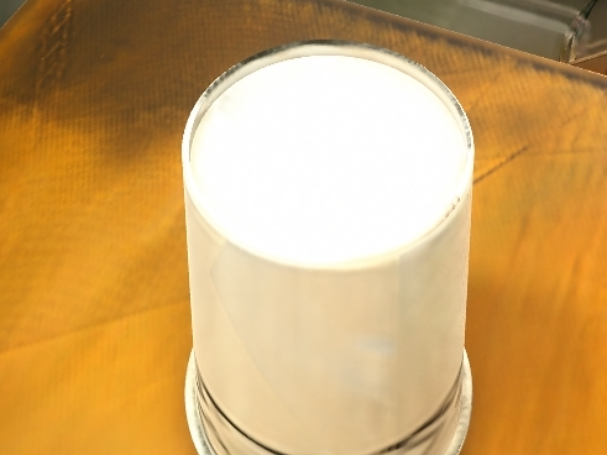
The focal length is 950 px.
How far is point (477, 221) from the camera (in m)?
0.275
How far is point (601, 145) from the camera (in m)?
0.295
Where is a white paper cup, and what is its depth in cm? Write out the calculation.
Location: (307, 310)
Opposite edges: (187, 247), (469, 247)
Span in the image = 469 − 187 = 282 px
True span ≈ 5.0 cm
Distance = focal length × true span ÷ span in the image = 950 × 5.0 ÷ 282 = 16.8 cm
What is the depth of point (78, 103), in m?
0.295
